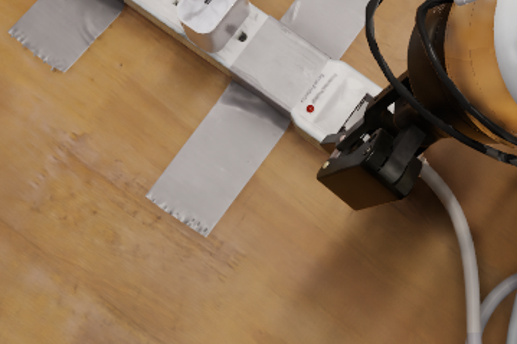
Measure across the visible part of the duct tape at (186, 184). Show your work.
Real size ≈ 4.7 cm
Edge pixels: (230, 75), (290, 120)
Size in pixels = √((290 − 230)² + (120 − 75)²) = 75 px
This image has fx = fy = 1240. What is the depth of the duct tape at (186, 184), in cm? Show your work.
Distance from the camera = focal length × real size / size in pixels = 1240 × 4.7 / 75 = 77.7 cm
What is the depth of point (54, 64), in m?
0.791
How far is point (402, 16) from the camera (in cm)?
80.6
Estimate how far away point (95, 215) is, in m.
0.772
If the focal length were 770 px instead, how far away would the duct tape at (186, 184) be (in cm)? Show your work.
Distance from the camera = focal length × real size / size in pixels = 770 × 4.7 / 75 = 48.3 cm
